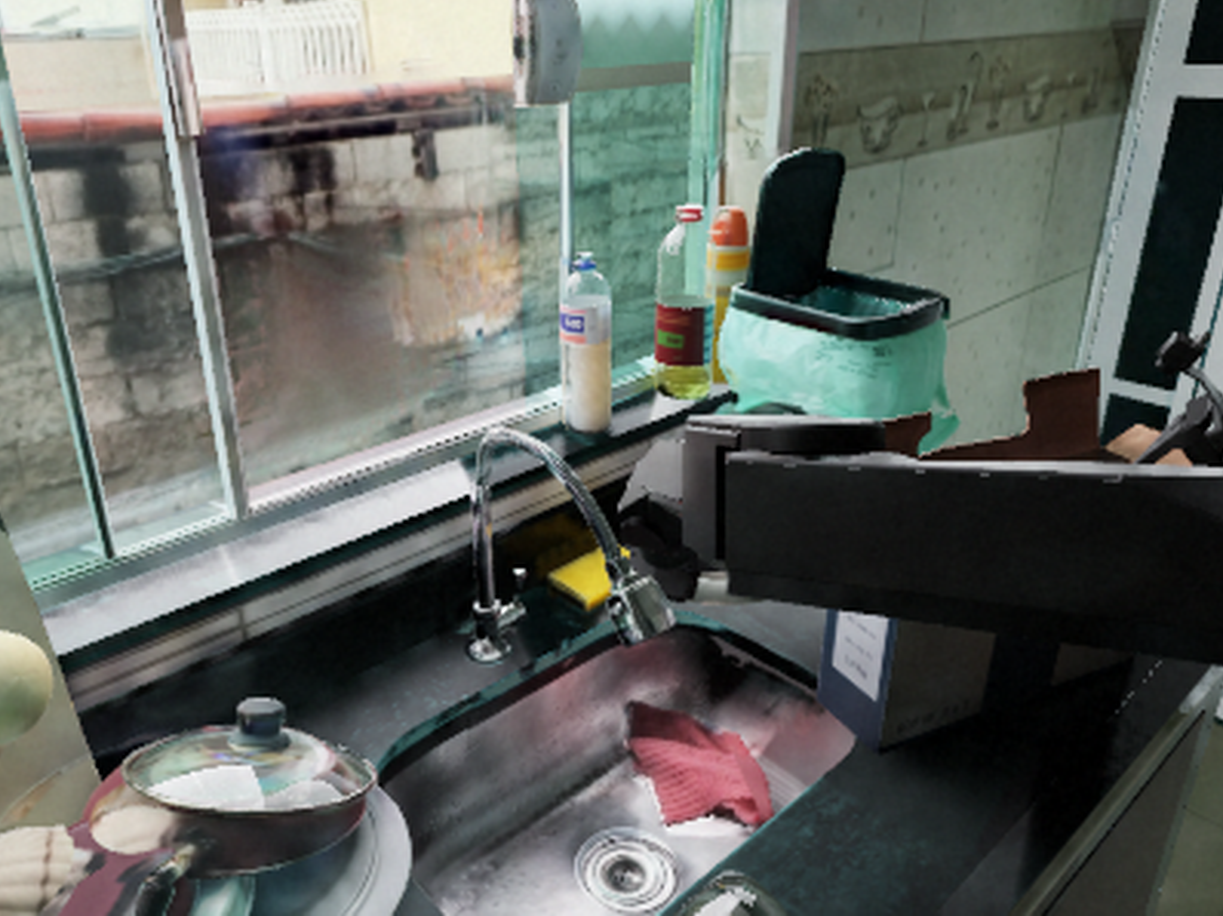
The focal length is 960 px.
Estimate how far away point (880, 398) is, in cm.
112.5
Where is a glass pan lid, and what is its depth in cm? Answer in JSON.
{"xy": [256, 760], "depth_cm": 77.5}
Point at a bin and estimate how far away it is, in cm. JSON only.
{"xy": [803, 232], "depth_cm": 125.1}
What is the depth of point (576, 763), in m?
1.078
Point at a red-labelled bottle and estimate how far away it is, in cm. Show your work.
Position in the image: (689, 364)
Endpoints: (685, 225), (685, 398)
Size in the image = 398 − 225 = 173 px
Actual size ≈ 23.2 cm
Depth = focal length × actual size / size in the image = 960 × 23.2 / 173 = 128.7 cm
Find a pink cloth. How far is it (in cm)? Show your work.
Position in the image: (683, 791)
Endpoints: (633, 763), (758, 763)
Size in the image = 758 − 633 = 125 px
Actual size ≈ 13.5 cm
Depth = focal length × actual size / size in the image = 960 × 13.5 / 125 = 103.7 cm
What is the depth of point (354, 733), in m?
0.928
